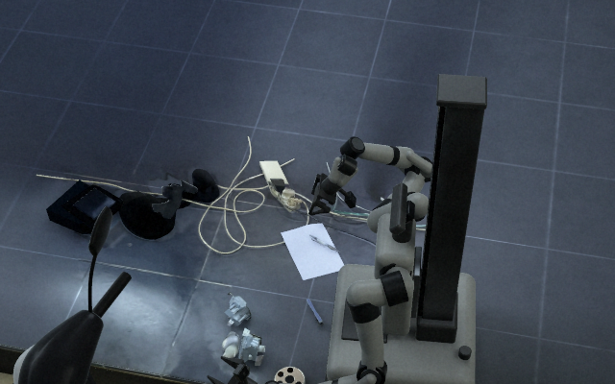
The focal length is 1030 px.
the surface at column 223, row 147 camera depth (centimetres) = 425
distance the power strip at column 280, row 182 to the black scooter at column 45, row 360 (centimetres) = 165
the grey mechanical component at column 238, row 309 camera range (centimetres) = 360
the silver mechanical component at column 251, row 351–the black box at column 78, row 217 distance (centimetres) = 91
